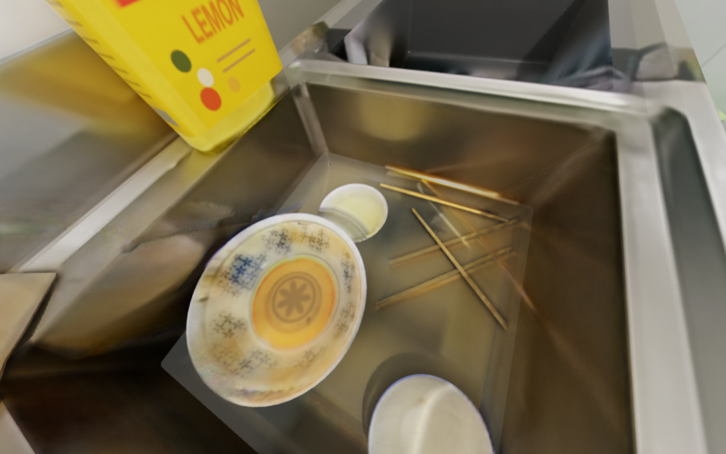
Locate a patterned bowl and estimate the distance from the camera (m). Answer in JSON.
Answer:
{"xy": [220, 356], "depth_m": 0.271}

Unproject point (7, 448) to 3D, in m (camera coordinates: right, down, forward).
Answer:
(-0.245, 0.152, 0.146)

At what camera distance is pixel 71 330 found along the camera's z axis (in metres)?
0.204

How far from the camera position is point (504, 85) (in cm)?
27.8

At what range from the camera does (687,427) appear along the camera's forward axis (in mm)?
114

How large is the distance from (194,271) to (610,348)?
428 millimetres

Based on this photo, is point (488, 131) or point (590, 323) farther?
point (488, 131)

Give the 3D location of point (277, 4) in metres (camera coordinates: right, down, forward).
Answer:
(-0.147, -0.382, 0.365)

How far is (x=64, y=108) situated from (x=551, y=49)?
932mm

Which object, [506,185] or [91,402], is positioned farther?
[506,185]

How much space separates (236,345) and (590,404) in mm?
361

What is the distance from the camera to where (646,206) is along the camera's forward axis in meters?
0.176

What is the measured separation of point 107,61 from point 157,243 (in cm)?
17.9

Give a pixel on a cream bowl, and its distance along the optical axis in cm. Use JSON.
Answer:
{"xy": [489, 440], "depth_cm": 21.5}

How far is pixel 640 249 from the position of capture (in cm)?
16.0

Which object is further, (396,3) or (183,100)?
(396,3)

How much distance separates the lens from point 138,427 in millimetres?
194

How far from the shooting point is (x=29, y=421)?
156mm

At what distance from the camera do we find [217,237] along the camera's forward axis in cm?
30.7
